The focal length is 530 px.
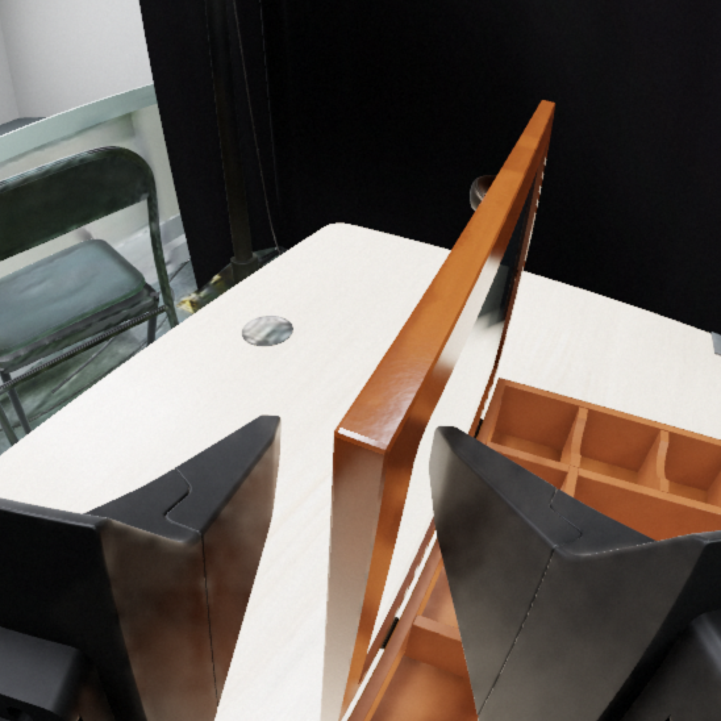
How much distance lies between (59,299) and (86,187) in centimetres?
28.5

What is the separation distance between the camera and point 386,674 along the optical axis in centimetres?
21.3

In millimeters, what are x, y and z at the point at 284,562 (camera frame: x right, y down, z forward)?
(-45, 126, 312)

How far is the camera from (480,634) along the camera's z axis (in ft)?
0.24

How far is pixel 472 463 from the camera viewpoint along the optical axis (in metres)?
0.09

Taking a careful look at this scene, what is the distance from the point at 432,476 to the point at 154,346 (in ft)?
1.42

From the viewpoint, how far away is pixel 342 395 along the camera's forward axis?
43.4cm

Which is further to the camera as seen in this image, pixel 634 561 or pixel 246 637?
pixel 246 637

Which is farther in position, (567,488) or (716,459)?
(716,459)

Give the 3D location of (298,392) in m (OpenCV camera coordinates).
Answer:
(-0.051, 0.027, 0.435)

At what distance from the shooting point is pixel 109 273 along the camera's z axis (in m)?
1.04

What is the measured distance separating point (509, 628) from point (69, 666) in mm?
56

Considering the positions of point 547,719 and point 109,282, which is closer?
point 547,719

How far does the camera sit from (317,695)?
24.6cm

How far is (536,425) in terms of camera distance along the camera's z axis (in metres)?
0.38

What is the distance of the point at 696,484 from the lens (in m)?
0.34

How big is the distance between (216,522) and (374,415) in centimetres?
2.5
